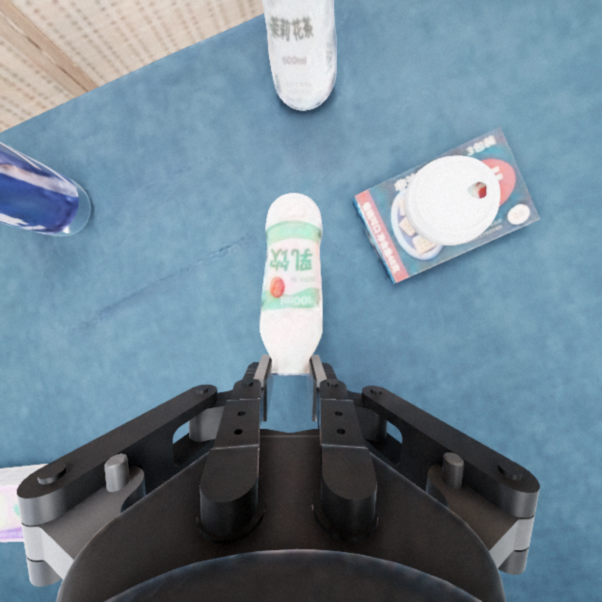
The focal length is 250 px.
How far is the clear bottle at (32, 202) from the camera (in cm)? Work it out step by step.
True size ≈ 6.7 cm
Edge pixels: (20, 228), (50, 168)
Size in the image = sqrt((50 - 20)^2 + (228 - 168)^2) = 67 px
Depth = focal length * true size / size in the image = 250 * 6.7 / 67 = 25.0 cm
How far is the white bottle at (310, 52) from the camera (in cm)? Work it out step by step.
True size ≈ 6.1 cm
Edge pixels: (269, 56), (336, 51)
Size in the image = sqrt((336 - 269)^2 + (56 - 51)^2) = 67 px
Depth = focal length * true size / size in the image = 250 * 6.1 / 67 = 22.8 cm
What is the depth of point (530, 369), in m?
0.241
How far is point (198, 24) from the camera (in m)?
0.562
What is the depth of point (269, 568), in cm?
2.3
